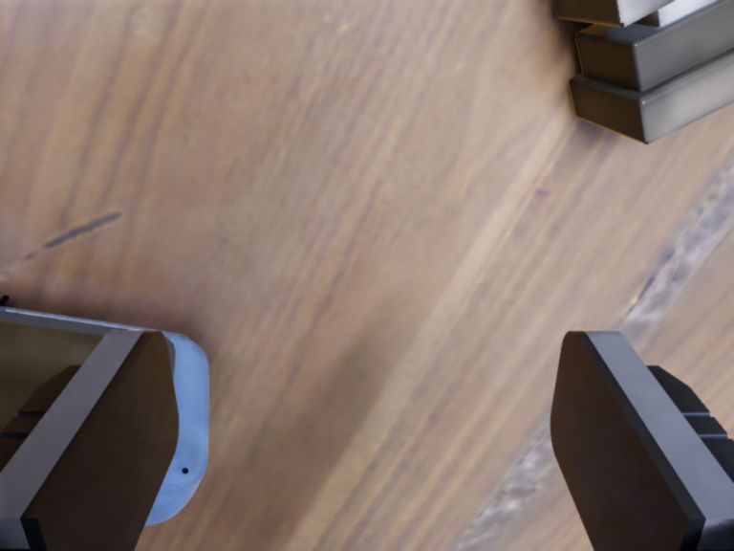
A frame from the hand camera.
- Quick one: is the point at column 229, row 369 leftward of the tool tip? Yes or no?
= Yes
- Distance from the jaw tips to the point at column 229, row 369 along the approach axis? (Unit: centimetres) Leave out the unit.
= 9.1
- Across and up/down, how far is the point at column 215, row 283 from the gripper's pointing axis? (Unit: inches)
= left by 1.8, then down by 1.0
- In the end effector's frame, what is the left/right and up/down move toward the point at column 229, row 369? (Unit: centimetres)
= left by 4.4, then down by 5.8
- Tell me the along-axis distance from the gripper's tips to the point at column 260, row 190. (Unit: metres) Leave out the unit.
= 0.091
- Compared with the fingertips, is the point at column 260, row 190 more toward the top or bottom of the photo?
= Top
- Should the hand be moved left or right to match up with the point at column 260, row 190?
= left
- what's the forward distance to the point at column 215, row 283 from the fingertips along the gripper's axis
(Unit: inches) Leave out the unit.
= 3.5
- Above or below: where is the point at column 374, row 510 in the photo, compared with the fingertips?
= Below
